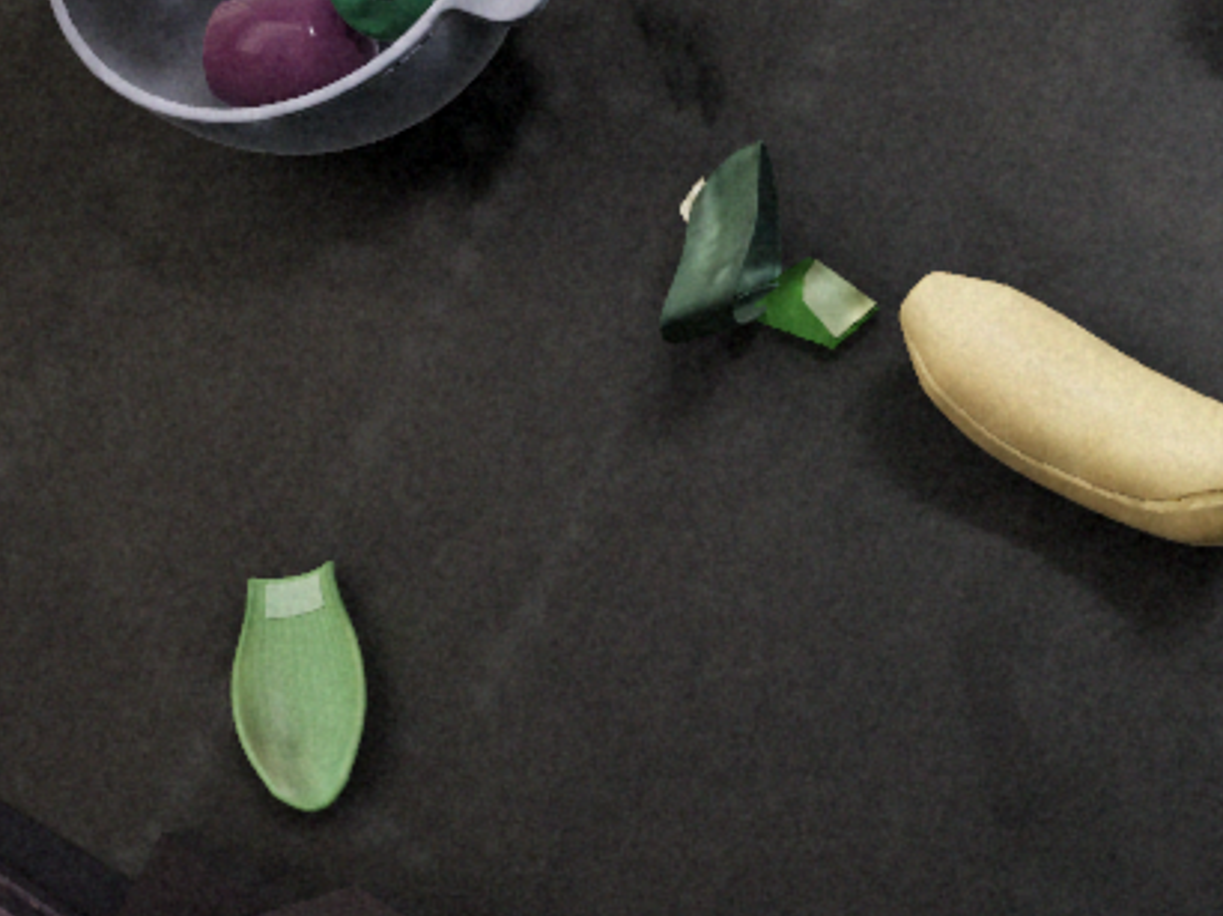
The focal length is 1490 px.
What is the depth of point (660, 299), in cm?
36.7
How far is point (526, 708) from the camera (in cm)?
35.4
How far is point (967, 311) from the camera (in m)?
0.309
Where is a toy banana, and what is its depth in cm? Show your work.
Location: (1078, 428)
Edges: (1054, 492), (1127, 358)
Apparent size = √((1127 - 1054)² + (492 - 358)²) = 153 px
Actual size ≈ 3.2 cm
Distance from the camera = focal length × actual size / apparent size = 1490 × 3.2 / 153 = 31.2 cm
